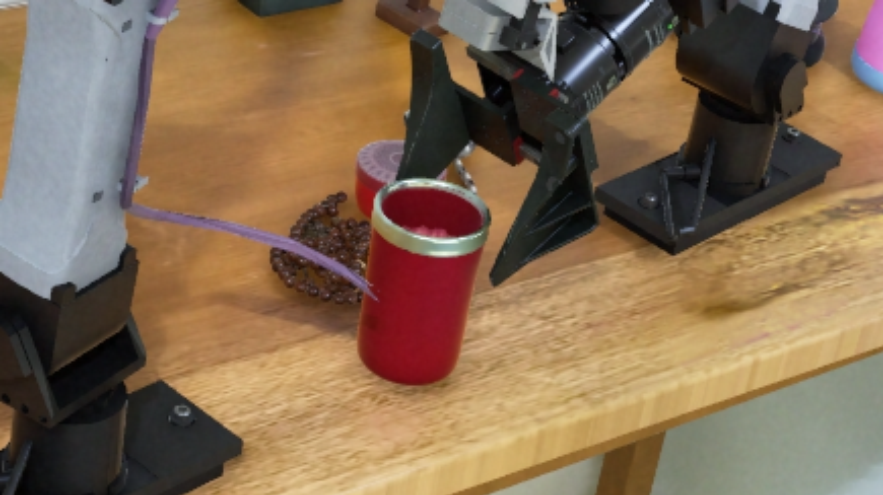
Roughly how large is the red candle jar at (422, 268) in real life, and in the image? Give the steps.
Physical size ~ 13.1 cm
Edge pixels: (403, 385), (437, 180)
Size in pixels = sqrt((437 - 403)**2 + (385 - 180)**2) = 208 px
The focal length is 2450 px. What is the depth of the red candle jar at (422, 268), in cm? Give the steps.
Depth = focal length * physical size / size in pixels = 2450 * 13.1 / 208 = 154.3 cm
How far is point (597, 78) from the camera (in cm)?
153.4
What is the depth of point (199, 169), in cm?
173.0
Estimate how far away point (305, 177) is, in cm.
174.6
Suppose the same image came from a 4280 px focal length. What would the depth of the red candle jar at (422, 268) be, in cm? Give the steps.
Depth = focal length * physical size / size in pixels = 4280 * 13.1 / 208 = 269.6 cm
